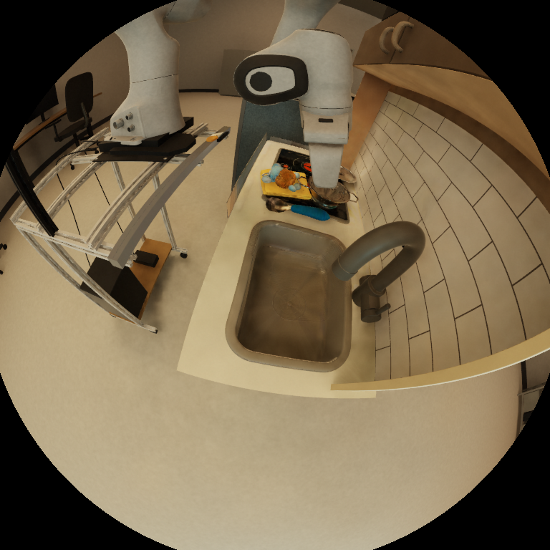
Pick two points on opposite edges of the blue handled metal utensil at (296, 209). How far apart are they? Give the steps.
Physical span ≈ 13.1 cm
Opposite edges: (265, 202), (330, 217)
Span in pixels = √((330 − 265)² + (217 − 202)²) = 67 px
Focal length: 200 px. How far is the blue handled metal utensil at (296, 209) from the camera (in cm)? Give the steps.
Depth = focal length × physical span ÷ span in pixels = 200 × 13.1 ÷ 67 = 39.1 cm
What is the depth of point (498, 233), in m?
0.101
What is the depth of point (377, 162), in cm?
37.3
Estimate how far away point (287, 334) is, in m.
0.330
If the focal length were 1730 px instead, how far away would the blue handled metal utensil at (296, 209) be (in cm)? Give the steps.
Depth = focal length × physical span ÷ span in pixels = 1730 × 13.1 ÷ 67 = 338.3 cm
